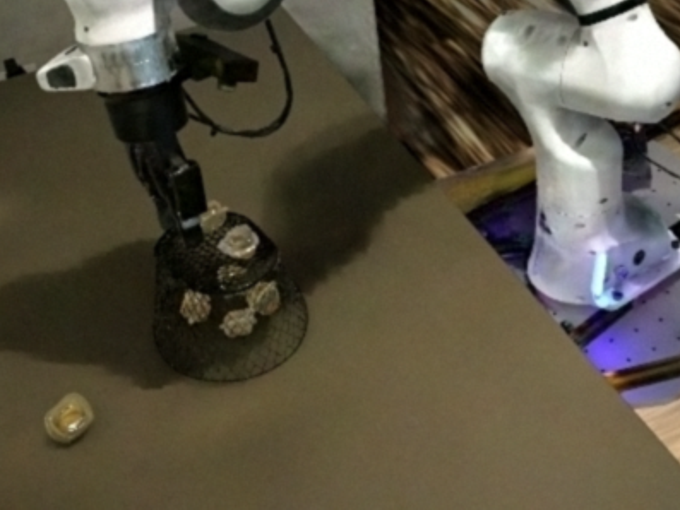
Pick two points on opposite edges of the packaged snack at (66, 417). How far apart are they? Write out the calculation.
Real size ~ 4.0 cm
Opposite edges: (56, 405), (80, 432)
Size in pixels = sqrt((80 - 56)**2 + (432 - 405)**2) = 36 px
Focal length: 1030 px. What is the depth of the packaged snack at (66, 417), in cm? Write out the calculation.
Distance from the camera = focal length * real size / size in pixels = 1030 * 4.0 / 36 = 114.4 cm
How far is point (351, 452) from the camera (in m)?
1.039
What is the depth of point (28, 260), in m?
1.332
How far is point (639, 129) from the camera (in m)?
1.543
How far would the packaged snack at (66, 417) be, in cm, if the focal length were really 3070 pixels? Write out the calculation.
Distance from the camera = focal length * real size / size in pixels = 3070 * 4.0 / 36 = 341.1 cm
